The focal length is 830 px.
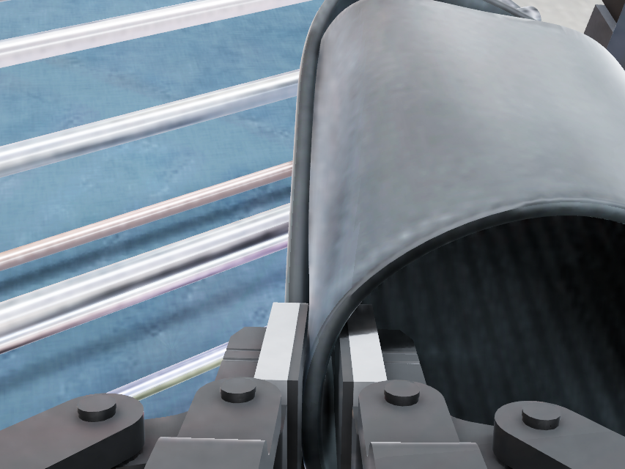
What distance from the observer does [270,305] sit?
1.614ft

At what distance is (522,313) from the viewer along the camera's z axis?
196 millimetres

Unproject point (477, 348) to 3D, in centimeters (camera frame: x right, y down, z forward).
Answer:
(3.7, 2.6, 18.7)

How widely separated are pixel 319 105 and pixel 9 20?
1.762 feet

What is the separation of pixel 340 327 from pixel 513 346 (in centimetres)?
6.6

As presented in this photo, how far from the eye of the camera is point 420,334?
0.613ft

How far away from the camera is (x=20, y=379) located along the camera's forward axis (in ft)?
1.438

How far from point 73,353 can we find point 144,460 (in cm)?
36.3

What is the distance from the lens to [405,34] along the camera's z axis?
7.35 inches

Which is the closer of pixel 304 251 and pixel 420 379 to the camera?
pixel 420 379

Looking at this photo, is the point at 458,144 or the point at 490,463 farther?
the point at 458,144

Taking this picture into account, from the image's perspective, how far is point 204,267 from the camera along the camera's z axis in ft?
1.524

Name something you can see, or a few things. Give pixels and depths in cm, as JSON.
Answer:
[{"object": "shoe rack", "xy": [31, 311], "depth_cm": 24.3}]

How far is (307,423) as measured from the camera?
0.138 metres

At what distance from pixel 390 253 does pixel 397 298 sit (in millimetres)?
57

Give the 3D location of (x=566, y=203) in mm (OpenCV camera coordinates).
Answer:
(42, -5, 135)

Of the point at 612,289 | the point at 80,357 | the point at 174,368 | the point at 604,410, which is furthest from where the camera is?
the point at 80,357

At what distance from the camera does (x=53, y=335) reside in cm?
46.0
